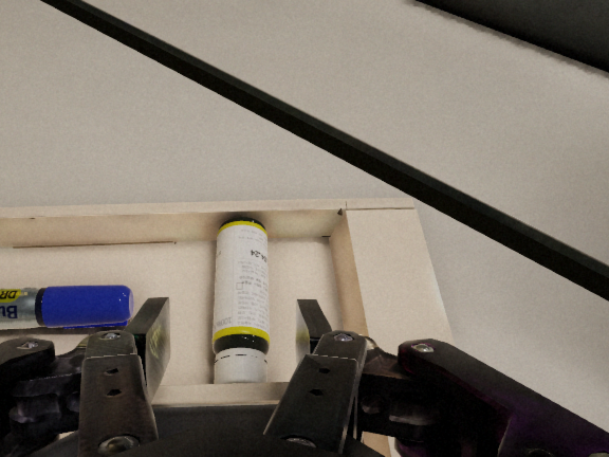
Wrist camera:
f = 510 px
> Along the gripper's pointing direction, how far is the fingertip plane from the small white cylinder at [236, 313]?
1.3 inches
